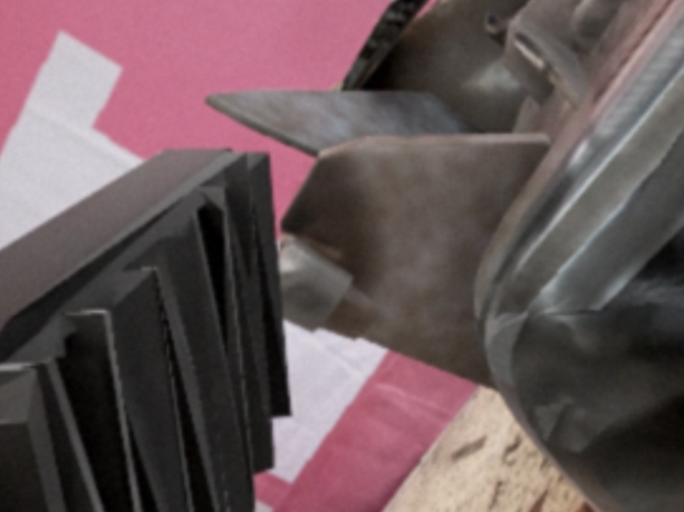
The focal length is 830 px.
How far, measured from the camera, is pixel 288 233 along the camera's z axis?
157 millimetres

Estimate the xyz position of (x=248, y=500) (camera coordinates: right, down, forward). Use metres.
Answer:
(-0.007, 0.021, 0.073)

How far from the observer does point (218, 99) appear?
16.4 cm

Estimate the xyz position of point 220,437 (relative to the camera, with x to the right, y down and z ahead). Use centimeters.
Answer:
(-0.9, 1.4, 6.9)

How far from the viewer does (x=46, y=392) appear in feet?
0.141

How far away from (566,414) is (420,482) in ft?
1.761

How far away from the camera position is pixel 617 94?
0.117m

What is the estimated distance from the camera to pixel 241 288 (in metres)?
0.073

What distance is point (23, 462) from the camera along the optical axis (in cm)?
4.0

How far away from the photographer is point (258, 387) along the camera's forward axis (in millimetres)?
78

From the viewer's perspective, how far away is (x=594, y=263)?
0.113m

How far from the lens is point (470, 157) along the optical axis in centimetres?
14.2

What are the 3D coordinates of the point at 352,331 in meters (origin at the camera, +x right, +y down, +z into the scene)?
(0.003, 0.015, 0.165)
